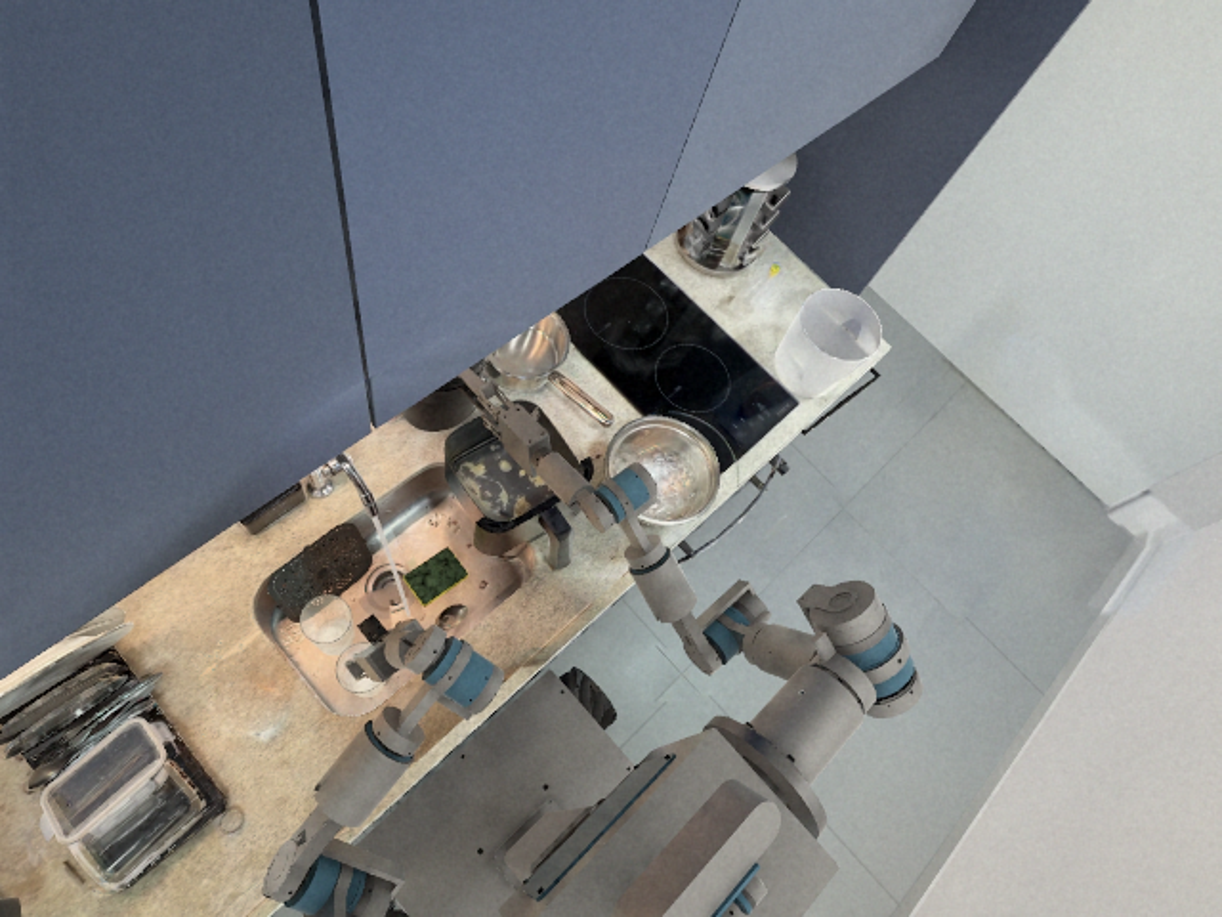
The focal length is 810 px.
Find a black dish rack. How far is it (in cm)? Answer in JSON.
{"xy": [203, 784], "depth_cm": 120.9}
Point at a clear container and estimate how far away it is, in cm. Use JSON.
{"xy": [180, 801], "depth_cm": 114.5}
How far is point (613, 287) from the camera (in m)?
1.72
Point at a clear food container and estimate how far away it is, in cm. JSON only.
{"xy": [84, 789], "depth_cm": 114.5}
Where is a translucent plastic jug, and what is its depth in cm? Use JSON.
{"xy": [814, 358], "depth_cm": 156.7}
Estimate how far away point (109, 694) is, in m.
1.21
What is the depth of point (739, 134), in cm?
96.5
